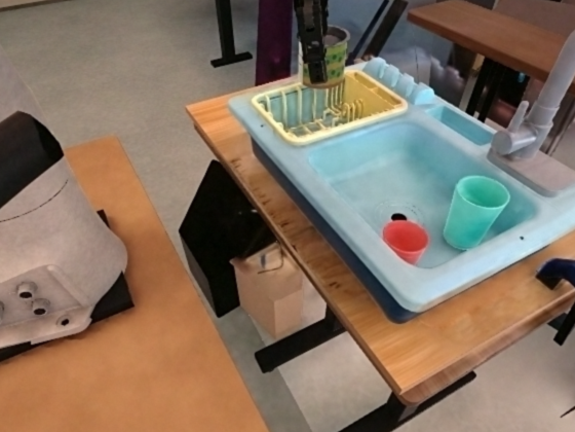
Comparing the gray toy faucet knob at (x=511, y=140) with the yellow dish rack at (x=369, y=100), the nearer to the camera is the gray toy faucet knob.
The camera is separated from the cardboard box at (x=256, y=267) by 1.076 m.
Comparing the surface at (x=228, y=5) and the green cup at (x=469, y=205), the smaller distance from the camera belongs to the green cup at (x=469, y=205).
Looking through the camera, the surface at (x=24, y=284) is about 0.379 m away.
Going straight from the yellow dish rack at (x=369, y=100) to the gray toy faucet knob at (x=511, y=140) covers 0.217 m.
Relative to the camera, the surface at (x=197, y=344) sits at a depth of 0.419 m.
